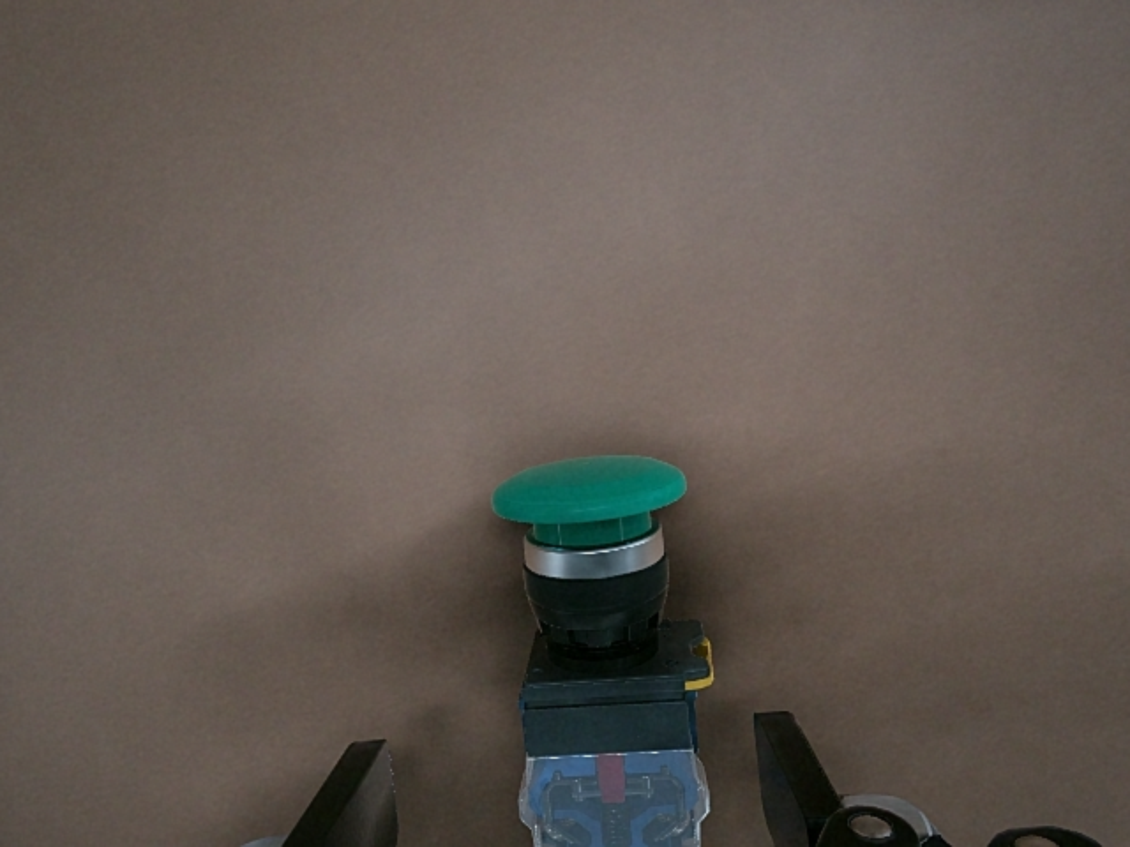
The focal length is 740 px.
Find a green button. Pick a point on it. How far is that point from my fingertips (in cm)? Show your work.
Where the fingertips would meet: pixel (580, 759), depth ≈ 15.2 cm
Green button: pixel (602, 574), depth ≈ 13.7 cm
Forward = object depth - fingertip depth = 13.7 - 15.2 = -1.5 cm
Right of the fingertips ≈ 0.4 cm
Down from the fingertips ≈ -4.1 cm
Total distance = sqrt(forward^2 + right^2 + down^2) = sqrt((-1.5)^2 + 0.4^2 + (-4.1)^2) = 4.4 cm
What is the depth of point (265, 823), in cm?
18.0
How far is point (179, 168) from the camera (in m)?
0.172
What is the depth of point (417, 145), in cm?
16.8
